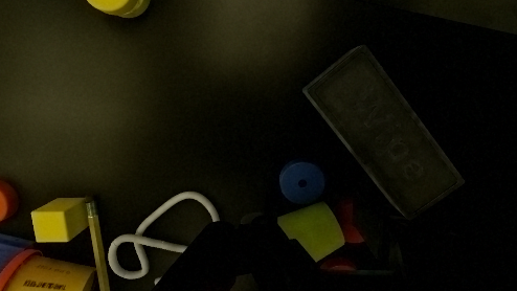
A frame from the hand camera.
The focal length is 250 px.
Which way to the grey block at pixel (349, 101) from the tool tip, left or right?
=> right
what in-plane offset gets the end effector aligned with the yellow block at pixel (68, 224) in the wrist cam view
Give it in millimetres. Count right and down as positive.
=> -184, 30
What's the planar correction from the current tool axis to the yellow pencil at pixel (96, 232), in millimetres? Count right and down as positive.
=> -175, 47
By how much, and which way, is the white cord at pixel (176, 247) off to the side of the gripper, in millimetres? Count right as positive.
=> -108
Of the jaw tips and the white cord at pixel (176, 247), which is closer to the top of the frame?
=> the jaw tips
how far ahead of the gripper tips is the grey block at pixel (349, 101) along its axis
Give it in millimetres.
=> 18
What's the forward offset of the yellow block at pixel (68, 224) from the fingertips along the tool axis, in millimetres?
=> 21
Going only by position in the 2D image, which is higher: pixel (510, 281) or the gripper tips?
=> the gripper tips
